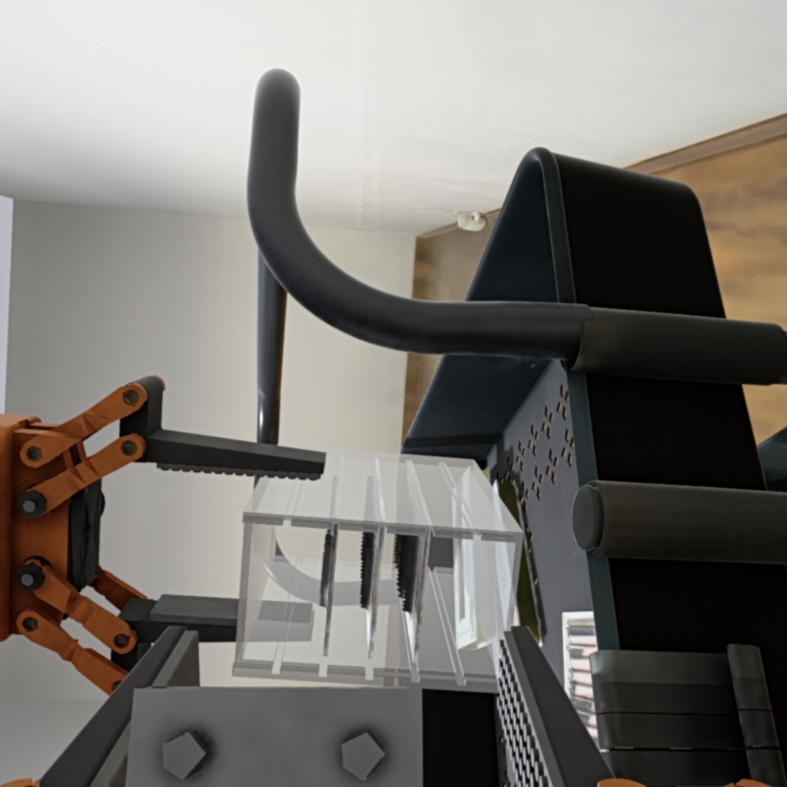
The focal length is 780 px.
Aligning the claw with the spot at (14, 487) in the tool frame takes 13.3 cm left and 1.7 cm up.
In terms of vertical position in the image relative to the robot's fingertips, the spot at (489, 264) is further up.
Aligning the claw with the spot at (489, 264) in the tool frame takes 5.9 cm right and 10.4 cm up.
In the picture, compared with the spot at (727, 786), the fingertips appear higher.
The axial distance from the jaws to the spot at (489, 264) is 20.7 cm.
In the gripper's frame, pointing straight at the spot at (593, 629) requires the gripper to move down.
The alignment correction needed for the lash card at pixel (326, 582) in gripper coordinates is 1.5 cm left and 2.0 cm down.
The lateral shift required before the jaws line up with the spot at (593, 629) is 10.9 cm right.
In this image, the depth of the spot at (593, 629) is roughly 38.4 cm.
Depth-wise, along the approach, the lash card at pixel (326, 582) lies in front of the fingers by 9.7 cm.
